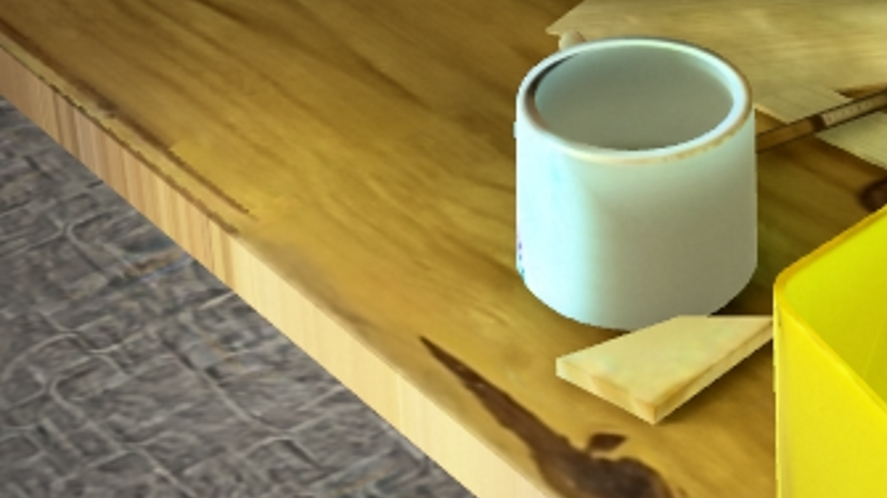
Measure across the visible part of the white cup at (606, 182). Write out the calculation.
Actual size ≈ 9.6 cm
Opposite edges: (516, 182), (756, 182)
Size in pixels = 756 - 516 = 240 px
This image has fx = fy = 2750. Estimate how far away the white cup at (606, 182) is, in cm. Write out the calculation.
Depth = focal length * actual size / size in pixels = 2750 * 9.6 / 240 = 110.0 cm
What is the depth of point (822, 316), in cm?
93.4
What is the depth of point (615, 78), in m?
1.141
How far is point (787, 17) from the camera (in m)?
1.305
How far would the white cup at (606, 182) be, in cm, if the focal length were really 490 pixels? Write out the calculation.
Depth = focal length * actual size / size in pixels = 490 * 9.6 / 240 = 19.6 cm
